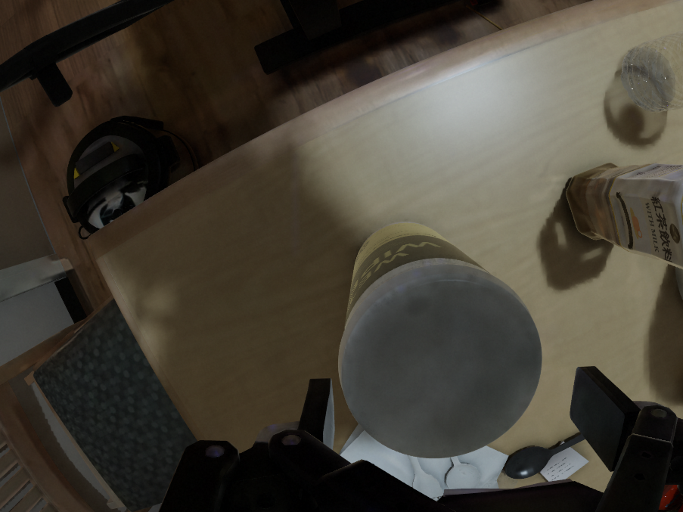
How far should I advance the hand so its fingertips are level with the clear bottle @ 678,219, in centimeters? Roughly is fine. 6 cm.
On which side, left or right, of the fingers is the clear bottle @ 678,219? Right.
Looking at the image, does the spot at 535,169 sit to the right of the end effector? Yes.
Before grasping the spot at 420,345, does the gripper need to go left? Yes.
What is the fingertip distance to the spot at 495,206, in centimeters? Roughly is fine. 24 cm.
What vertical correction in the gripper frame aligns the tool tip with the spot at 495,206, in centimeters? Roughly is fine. Up by 5 cm.
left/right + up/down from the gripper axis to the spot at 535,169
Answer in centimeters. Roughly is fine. Right by 11 cm and up by 9 cm.
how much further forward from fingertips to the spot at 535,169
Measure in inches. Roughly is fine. 9 in.
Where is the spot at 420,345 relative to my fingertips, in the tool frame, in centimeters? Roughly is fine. Left by 1 cm, up by 1 cm and forward by 1 cm.
